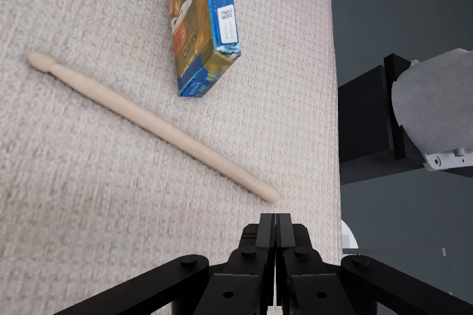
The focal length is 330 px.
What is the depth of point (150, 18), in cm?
31.8
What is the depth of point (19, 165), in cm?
23.0
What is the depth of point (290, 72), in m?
0.40
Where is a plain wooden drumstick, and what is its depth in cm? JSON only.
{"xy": [262, 190], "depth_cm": 31.6}
